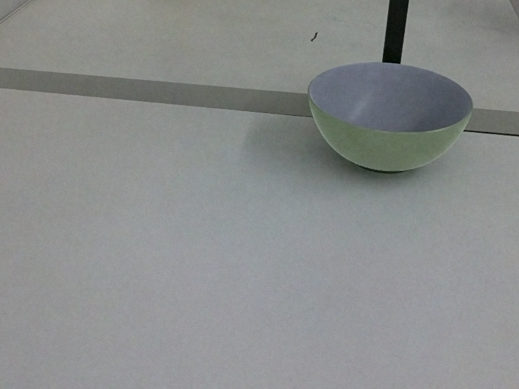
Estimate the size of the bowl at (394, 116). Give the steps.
Physical span ~ 11.7 cm
Edge pixels: (313, 118), (469, 118)
Apparent span = 469 - 313 = 156 px
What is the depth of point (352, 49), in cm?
82.3
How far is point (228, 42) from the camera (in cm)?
81.8
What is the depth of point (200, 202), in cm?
53.2
